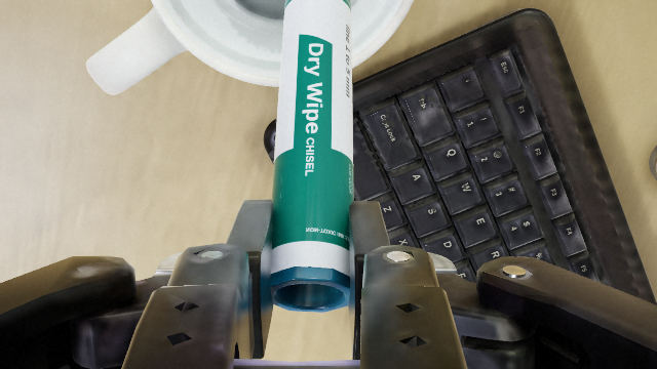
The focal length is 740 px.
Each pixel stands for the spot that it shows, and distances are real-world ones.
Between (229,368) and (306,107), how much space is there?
9.6 centimetres

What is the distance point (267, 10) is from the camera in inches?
12.52

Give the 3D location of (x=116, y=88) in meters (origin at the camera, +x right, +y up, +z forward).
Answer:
(-0.072, 0.033, 0.251)

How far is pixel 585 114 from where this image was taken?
0.333 meters

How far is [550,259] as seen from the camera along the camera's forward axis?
35.6 cm

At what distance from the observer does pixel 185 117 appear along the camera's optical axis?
353mm

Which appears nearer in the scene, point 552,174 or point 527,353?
point 527,353

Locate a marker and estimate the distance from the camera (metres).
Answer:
[309,27], 0.182 metres

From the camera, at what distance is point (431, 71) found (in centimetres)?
32.7

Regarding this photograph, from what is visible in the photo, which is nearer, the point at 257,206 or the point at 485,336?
the point at 485,336

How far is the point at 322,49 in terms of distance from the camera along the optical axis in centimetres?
17.8

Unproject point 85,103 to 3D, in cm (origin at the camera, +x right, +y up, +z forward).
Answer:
(-11.5, 3.9, 34.9)

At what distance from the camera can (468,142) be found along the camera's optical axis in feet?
1.104

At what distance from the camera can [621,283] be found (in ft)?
1.190

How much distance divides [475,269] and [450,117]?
0.079 m

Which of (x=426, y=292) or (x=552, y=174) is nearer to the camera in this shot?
(x=426, y=292)

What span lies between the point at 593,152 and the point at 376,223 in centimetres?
22.1

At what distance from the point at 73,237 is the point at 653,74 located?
297 millimetres
